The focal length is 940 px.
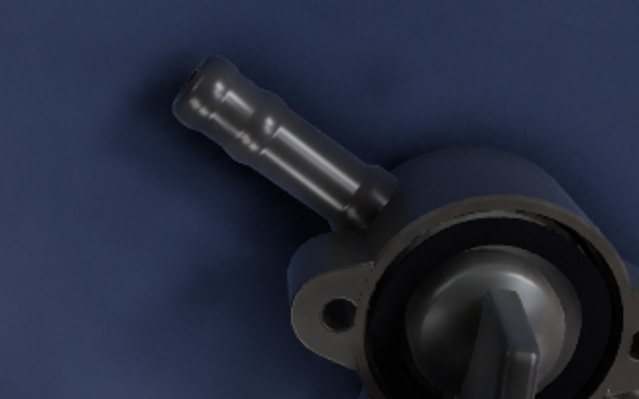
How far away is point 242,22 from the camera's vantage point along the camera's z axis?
7.5cm

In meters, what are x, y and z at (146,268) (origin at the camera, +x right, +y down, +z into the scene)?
(-0.015, 0.006, 0.082)

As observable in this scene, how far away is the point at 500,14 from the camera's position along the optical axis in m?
0.076

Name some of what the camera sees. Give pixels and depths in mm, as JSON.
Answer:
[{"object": "metal fitting", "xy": [415, 191], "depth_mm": 71}]

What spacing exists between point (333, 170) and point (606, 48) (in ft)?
0.082

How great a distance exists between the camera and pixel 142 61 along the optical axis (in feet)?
0.248

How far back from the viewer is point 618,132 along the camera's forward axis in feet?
0.262

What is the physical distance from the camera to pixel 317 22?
7.5 cm

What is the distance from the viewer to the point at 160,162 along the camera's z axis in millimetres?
79

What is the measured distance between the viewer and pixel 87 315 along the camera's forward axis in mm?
83

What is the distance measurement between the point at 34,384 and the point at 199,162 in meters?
0.027

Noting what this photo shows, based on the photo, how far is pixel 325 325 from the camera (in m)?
0.069

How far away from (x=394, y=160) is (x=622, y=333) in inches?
0.89

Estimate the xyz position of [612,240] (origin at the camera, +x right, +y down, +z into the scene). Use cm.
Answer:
(2.6, 0.4, 8.3)

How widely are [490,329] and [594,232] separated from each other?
0.43 inches
